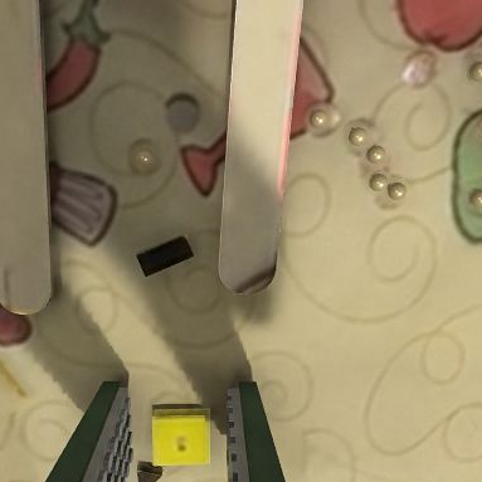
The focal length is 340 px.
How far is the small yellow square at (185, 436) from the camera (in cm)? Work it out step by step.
Physical size: about 1.6 cm
Opposite edges: (152, 436), (209, 436)
Size in pixels = 209 - 152 = 57 px
Depth = focal length * physical size / size in pixels = 340 * 1.6 / 57 = 9.5 cm
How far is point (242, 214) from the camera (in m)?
0.081
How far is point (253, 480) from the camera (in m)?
0.063
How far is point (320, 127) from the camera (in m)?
0.080
